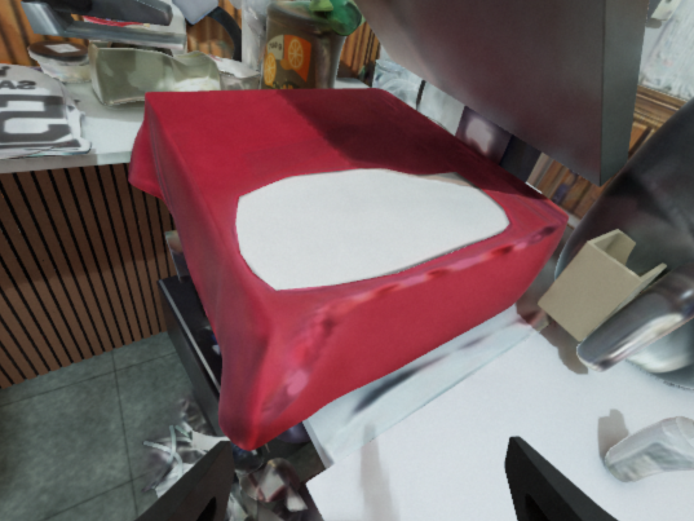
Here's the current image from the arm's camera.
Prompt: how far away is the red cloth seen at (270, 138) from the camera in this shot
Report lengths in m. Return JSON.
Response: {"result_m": 0.430}

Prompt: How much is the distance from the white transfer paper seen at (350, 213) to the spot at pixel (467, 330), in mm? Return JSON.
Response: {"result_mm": 191}

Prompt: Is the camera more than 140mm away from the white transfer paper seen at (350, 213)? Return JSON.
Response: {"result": true}

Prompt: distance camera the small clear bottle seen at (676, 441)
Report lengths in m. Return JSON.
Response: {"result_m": 0.268}

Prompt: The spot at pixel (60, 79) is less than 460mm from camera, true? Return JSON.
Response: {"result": false}

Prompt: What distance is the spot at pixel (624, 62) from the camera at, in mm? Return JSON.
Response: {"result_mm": 252}

